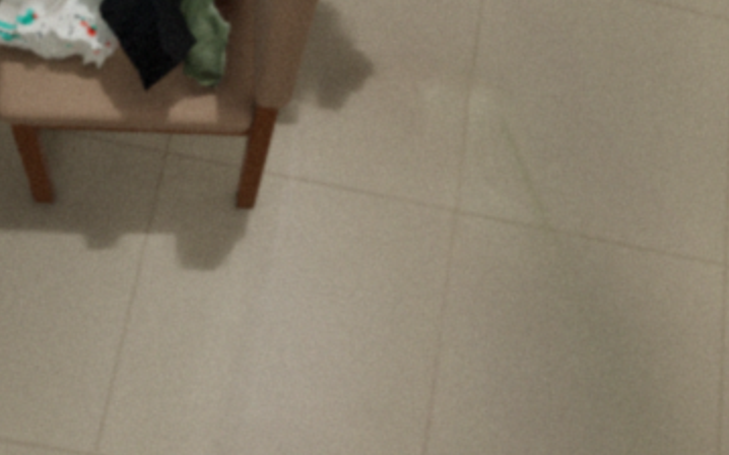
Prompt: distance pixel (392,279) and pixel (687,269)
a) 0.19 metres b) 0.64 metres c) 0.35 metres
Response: b

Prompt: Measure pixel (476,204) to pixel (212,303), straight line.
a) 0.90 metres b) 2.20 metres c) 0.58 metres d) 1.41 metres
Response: c

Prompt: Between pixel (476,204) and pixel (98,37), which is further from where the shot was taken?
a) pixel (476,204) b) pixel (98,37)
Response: a

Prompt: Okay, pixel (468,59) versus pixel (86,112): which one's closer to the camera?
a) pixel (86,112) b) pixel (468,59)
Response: a

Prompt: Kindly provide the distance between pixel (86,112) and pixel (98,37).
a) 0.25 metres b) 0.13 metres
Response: b

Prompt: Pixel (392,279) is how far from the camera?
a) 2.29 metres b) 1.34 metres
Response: a

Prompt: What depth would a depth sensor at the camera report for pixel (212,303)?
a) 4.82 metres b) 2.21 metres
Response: b

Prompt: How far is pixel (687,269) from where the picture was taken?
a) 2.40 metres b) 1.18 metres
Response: a

